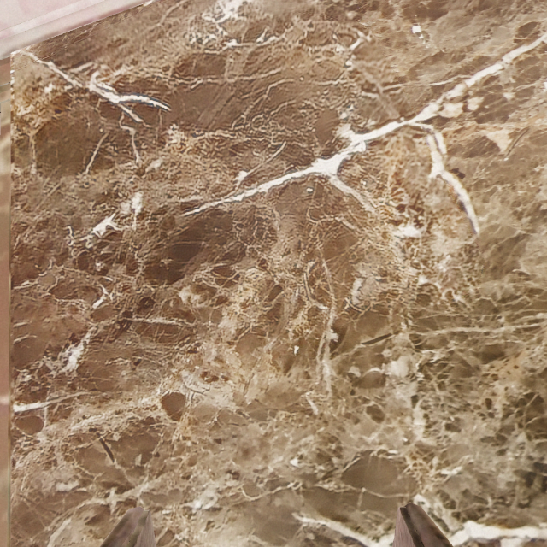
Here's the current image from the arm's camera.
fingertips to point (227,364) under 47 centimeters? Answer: yep
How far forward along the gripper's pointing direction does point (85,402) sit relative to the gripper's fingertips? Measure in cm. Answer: 17.3 centimeters
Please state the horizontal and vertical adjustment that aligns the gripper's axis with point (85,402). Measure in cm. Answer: left: 12.1 centimeters; down: 11.3 centimeters
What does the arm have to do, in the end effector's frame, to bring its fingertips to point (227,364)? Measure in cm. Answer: left: 3.0 centimeters; down: 8.3 centimeters; forward: 17.2 centimeters
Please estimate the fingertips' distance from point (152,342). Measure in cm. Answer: 22.1 centimeters
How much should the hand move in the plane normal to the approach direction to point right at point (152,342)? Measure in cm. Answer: left: 7.9 centimeters; down: 7.9 centimeters
